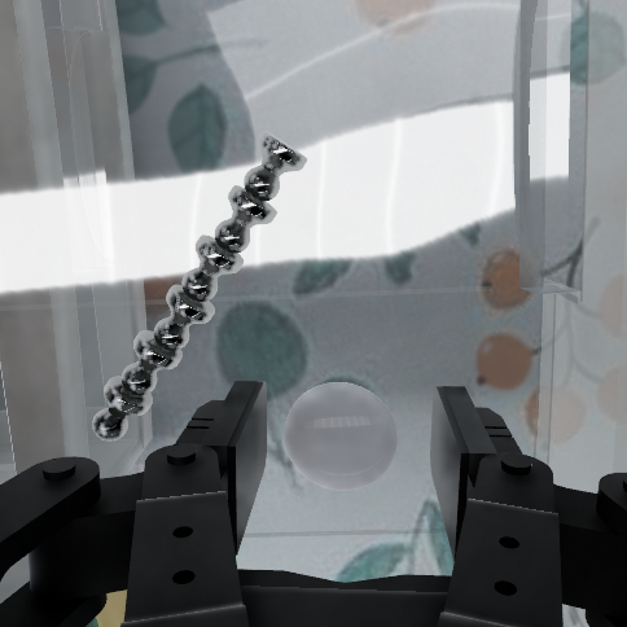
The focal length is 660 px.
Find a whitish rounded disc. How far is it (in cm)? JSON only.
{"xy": [345, 426], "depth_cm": 15.2}
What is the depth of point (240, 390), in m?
0.146
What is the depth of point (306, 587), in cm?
8.4
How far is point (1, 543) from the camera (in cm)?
8.9
